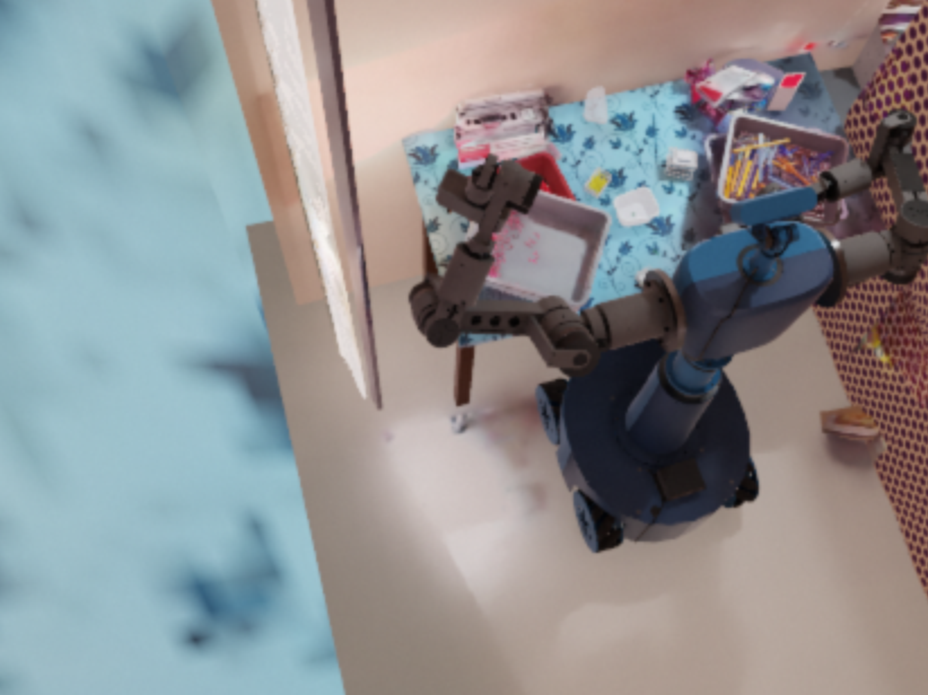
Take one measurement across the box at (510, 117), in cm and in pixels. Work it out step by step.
True span ≈ 21.3 cm
Endpoints: (463, 124), (548, 113)
Span in pixels = √((548 - 463)² + (124 - 113)²) = 86 px
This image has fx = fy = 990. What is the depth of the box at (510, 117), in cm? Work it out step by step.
Distance from the camera = focal length · true span / span in pixels = 990 · 21.3 / 86 = 245.2 cm
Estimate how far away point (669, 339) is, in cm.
192.4
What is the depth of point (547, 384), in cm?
287.2
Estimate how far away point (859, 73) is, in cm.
280.3
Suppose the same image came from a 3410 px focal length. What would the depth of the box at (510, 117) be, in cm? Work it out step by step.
Distance from the camera = focal length · true span / span in pixels = 3410 · 21.3 / 86 = 844.6 cm
